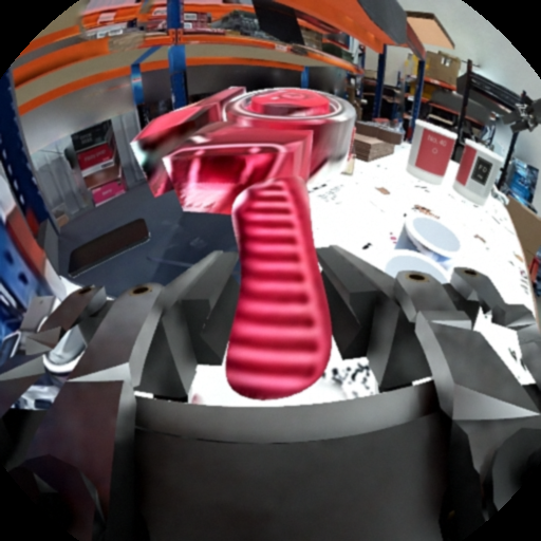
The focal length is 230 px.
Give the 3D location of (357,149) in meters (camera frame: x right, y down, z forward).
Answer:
(0.300, -0.416, 0.670)

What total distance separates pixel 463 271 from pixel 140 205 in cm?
52.6

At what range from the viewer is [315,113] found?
13.0cm

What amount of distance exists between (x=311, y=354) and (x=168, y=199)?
1.542ft

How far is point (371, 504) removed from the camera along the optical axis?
0.033 feet

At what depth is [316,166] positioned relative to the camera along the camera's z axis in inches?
5.75

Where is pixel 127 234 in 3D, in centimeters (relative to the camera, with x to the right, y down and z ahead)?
(-24.3, -6.2, 33.2)

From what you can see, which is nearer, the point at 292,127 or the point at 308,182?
the point at 292,127

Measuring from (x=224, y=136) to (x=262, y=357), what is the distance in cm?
12.2

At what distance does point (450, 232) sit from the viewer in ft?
0.822

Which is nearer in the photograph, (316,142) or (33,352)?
(33,352)

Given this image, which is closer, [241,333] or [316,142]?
[241,333]

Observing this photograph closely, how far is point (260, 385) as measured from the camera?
0.065 m

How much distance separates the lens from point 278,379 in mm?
66

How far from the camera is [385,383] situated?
0.158 ft

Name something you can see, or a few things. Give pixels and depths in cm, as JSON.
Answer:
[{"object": "red tape gun", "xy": [280, 331], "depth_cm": 7.4}]

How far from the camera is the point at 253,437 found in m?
0.019

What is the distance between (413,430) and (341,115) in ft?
0.549
